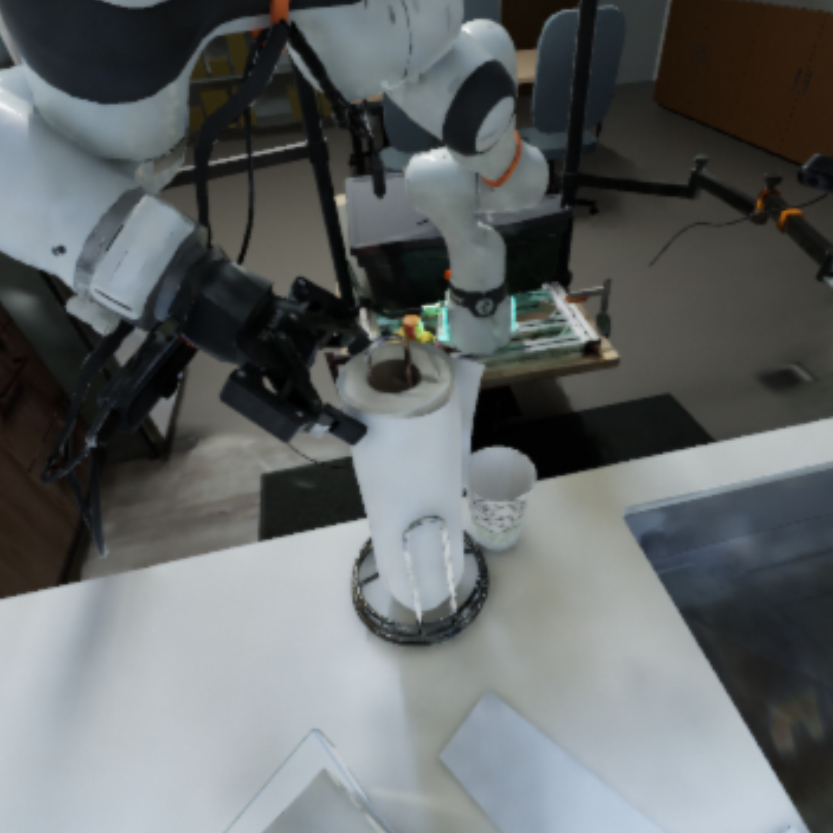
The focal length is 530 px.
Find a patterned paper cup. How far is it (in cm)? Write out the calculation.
Position in the image: (512, 483)
Edges: (490, 548), (506, 447)
Span in the image = √((506 − 490)² + (548 − 447)²) = 102 px
Physical span ≈ 12.9 cm
Depth = focal length × physical span ÷ span in the image = 530 × 12.9 ÷ 102 = 67.0 cm
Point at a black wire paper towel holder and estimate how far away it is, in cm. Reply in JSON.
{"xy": [398, 642], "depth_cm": 58.9}
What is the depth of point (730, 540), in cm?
85.8
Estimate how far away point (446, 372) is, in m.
0.435
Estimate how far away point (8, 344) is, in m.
1.527
